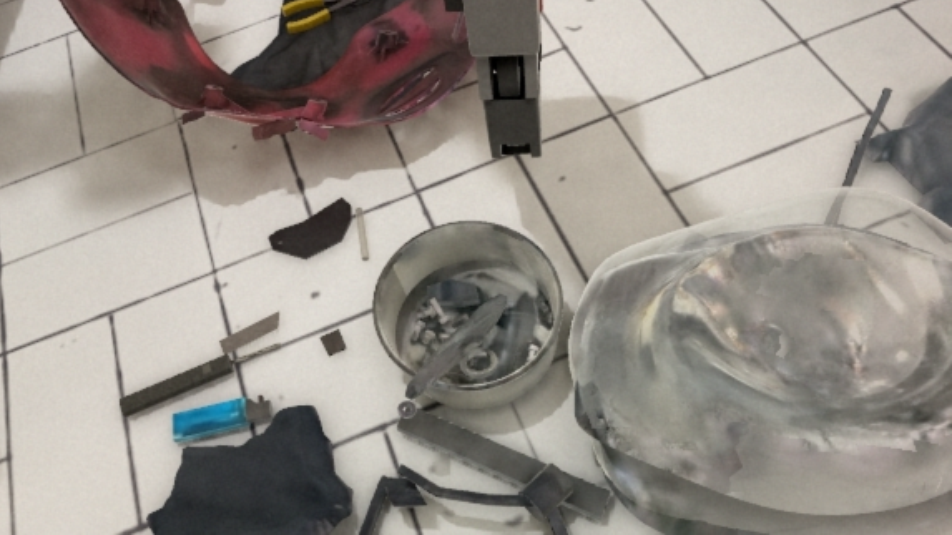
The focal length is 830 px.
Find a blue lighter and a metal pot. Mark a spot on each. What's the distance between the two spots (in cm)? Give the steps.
Blue lighter: pixel (218, 414), depth ≈ 66.0 cm
Metal pot: pixel (464, 260), depth ≈ 70.8 cm
Offset across the image ≈ 23.3 cm
Depth offset = 70.8 - 66.0 = 4.8 cm
Distance = √(offset across the image² + depth offset²) = √(23.3² + 4.8²) = 23.8 cm
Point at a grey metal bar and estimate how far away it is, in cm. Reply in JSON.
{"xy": [502, 462], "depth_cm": 60.2}
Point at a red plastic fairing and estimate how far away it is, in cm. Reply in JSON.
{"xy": [168, 45], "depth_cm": 78.5}
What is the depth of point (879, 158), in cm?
70.2
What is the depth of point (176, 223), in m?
0.79
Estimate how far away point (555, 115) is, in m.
0.79
